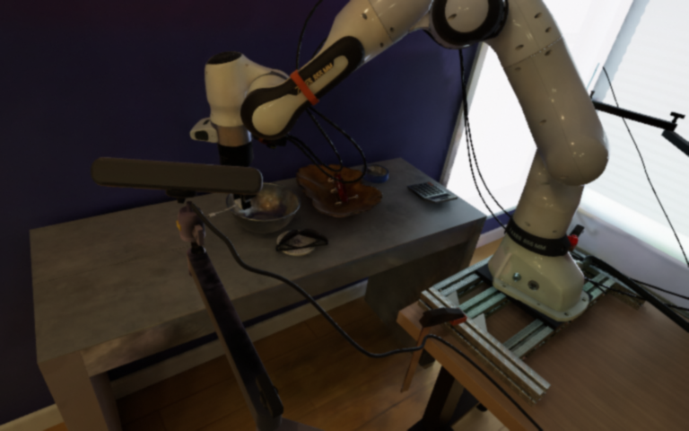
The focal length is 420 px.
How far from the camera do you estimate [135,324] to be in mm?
830

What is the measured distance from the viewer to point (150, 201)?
1.171 metres

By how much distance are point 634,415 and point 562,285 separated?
25.4 centimetres

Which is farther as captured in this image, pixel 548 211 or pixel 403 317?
pixel 403 317

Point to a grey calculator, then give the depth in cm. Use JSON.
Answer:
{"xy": [422, 192], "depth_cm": 138.5}

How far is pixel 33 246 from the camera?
982 mm

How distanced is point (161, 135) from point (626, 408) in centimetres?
119.1

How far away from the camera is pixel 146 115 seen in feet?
3.430

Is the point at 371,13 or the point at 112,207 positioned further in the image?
the point at 112,207

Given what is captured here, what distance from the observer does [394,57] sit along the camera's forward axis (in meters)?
1.398

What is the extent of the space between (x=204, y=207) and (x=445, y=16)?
82.2 centimetres

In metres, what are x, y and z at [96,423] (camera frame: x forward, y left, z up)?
(0.888, 0.527, -0.441)

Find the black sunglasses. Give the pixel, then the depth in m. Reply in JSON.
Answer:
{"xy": [312, 234], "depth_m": 1.109}

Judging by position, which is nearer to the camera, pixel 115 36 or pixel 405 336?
pixel 115 36

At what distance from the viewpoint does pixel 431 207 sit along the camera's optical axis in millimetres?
1342

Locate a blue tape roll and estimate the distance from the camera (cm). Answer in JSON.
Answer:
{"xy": [376, 169], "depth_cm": 150.1}

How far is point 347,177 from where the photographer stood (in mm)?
1380

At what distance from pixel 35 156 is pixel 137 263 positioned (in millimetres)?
333

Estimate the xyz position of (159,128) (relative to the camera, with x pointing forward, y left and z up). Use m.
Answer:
(1.080, 0.479, 0.224)

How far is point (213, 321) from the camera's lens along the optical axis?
0.428m
